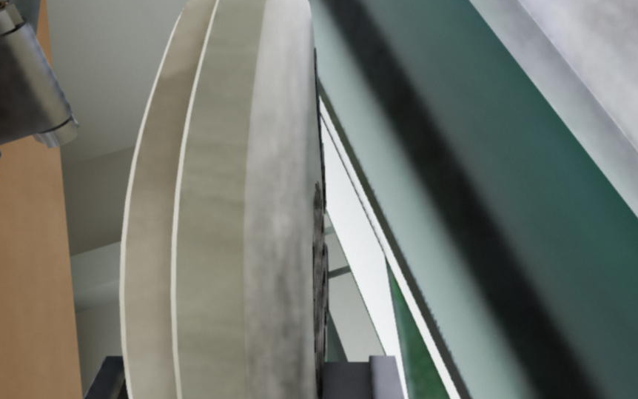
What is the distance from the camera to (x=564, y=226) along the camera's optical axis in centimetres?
32.5

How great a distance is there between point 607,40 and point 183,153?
0.170 m

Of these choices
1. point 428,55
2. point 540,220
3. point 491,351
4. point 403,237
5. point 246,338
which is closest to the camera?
point 246,338

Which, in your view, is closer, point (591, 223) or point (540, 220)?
point (591, 223)

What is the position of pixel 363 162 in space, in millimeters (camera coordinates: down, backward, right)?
(-41, -774, 49)

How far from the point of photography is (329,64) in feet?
2.601

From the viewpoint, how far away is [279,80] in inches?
4.00

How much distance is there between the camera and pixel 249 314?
0.276ft

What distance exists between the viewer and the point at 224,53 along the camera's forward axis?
10.6 centimetres

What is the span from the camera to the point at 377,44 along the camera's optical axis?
56.0cm

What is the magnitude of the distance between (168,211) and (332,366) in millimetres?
41

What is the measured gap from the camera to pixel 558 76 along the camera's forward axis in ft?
0.857

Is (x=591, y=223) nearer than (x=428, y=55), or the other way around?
(x=591, y=223)

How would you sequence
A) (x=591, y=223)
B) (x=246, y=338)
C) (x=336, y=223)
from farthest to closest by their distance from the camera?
(x=336, y=223)
(x=591, y=223)
(x=246, y=338)

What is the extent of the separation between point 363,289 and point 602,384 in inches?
26.93

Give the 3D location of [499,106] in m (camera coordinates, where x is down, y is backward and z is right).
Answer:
(-0.048, -0.357, 0.092)

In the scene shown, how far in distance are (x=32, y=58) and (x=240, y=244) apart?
0.281 ft

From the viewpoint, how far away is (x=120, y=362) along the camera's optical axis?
11.4 centimetres

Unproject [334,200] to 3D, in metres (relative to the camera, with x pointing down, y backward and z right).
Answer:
(0.001, -1.028, 0.022)

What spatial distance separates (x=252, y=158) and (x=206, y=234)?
1.2 cm

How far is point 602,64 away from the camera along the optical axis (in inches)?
8.77

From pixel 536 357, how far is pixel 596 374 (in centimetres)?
7.8
